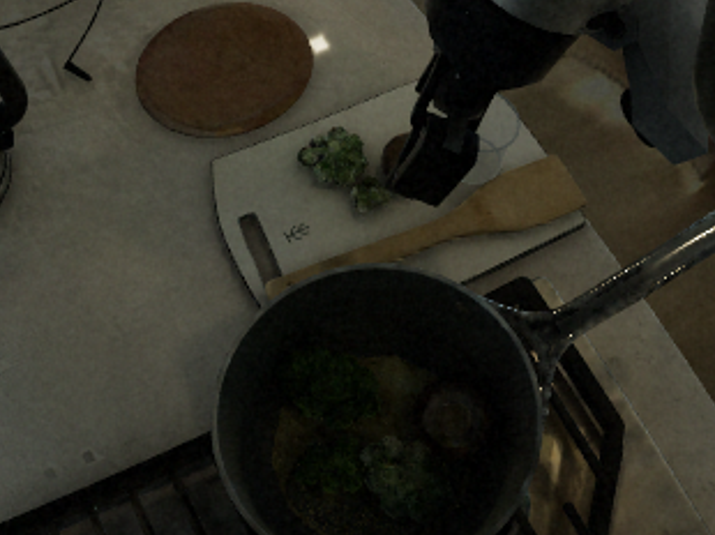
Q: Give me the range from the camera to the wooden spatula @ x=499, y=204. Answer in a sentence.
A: Measured from the camera, the wooden spatula @ x=499, y=204 is 64.9 cm away.
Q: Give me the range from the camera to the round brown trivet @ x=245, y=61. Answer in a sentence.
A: Measured from the camera, the round brown trivet @ x=245, y=61 is 76.8 cm away.
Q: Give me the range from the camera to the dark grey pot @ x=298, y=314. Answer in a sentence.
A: Measured from the camera, the dark grey pot @ x=298, y=314 is 50.0 cm away.
